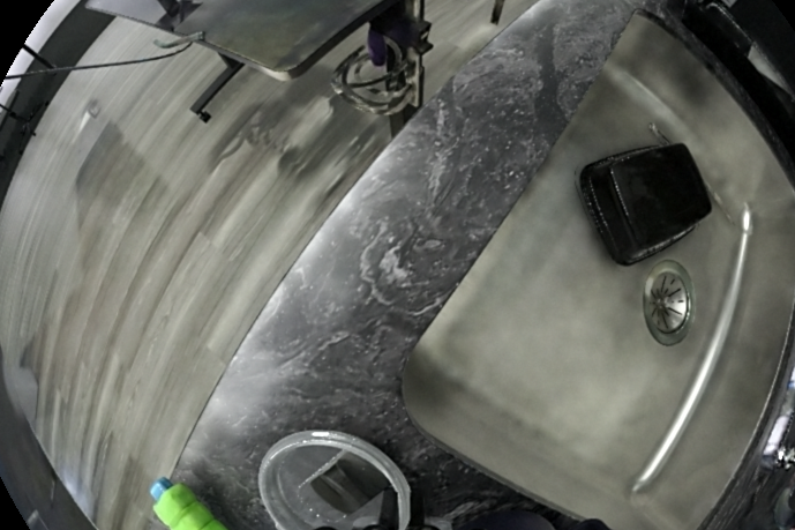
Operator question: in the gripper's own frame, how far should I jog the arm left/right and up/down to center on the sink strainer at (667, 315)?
right 14 in, up 4 in
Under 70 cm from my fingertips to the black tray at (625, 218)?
yes
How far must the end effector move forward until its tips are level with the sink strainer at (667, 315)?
8 in
